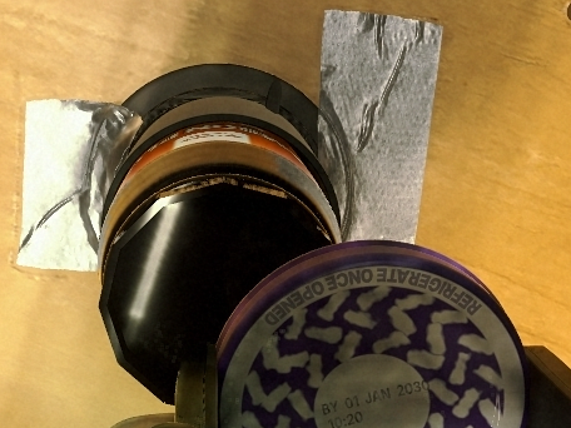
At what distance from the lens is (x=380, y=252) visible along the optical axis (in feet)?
0.489

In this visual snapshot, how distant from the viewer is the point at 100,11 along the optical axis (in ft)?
0.975

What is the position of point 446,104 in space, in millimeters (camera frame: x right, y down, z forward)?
(66, -45, 319)

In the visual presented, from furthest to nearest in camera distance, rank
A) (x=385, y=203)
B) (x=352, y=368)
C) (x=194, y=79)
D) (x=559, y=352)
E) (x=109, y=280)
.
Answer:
(x=559, y=352) → (x=385, y=203) → (x=194, y=79) → (x=109, y=280) → (x=352, y=368)

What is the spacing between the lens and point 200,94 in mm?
301

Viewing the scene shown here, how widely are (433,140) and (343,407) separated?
186 millimetres

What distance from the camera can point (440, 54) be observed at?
31.4 cm

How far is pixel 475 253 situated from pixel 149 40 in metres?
0.163

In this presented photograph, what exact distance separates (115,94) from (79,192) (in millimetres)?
43

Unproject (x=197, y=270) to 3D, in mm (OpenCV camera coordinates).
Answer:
(-22, 14, 193)

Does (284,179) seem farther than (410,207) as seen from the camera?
No

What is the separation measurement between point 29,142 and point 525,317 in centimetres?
22.6

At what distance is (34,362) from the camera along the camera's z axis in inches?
12.87

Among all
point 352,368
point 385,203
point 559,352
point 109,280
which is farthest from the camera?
point 559,352

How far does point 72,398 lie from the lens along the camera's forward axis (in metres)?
0.332

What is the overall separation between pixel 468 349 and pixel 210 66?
0.602 feet

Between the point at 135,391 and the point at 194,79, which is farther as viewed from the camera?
the point at 135,391

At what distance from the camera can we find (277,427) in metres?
0.155

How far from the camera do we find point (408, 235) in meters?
0.330

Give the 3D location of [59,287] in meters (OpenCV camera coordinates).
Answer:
(-0.096, 0.031, 0.320)

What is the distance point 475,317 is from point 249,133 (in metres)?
0.108

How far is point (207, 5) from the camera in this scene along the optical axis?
0.301 meters

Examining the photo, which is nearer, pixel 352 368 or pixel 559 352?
pixel 352 368
